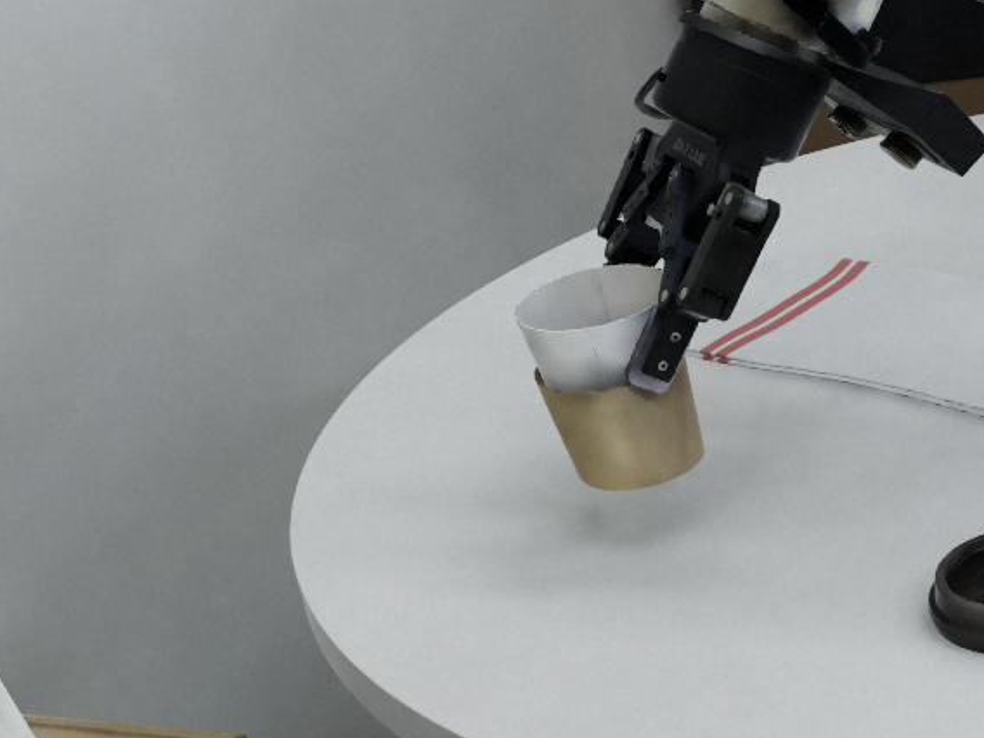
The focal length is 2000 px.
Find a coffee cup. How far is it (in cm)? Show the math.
Position in the image: (643, 451)
Endpoints: (582, 270), (640, 488)
Apparent size = sqrt((640 - 582)^2 + (488 - 270)^2) = 226 px
Physical size ≈ 11.3 cm
Depth = focal length * physical size / apparent size = 2000 * 11.3 / 226 = 100.0 cm
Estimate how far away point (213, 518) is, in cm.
154.9
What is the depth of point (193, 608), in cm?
152.4
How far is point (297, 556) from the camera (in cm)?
107.3
